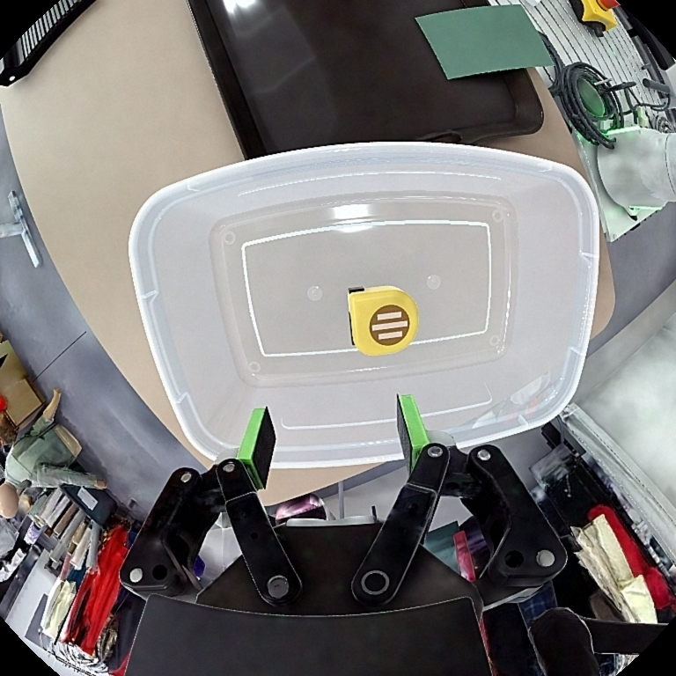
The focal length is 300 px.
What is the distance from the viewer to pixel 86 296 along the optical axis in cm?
26.8

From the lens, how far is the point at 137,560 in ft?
0.21

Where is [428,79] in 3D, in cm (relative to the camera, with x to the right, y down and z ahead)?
(8.3, -23.7, 19.6)

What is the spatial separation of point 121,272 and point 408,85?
341mm

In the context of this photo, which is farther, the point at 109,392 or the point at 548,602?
the point at 109,392

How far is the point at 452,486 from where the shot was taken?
0.334 ft

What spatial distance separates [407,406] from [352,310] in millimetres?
123

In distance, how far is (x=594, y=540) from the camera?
66.4cm

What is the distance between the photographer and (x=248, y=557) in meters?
0.07

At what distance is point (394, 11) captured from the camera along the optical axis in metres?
0.16

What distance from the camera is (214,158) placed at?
8.94 inches

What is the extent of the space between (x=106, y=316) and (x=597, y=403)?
215.1cm

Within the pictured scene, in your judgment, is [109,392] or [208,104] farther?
[109,392]

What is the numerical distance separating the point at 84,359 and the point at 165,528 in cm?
179.7

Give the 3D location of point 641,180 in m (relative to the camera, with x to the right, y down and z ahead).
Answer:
(0.471, -0.244, 0.248)

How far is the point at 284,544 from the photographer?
3.06 inches

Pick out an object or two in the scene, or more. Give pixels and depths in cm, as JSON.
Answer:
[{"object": "tape measure", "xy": [370, 323], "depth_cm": 24.7}]

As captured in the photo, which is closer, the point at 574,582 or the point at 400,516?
the point at 400,516
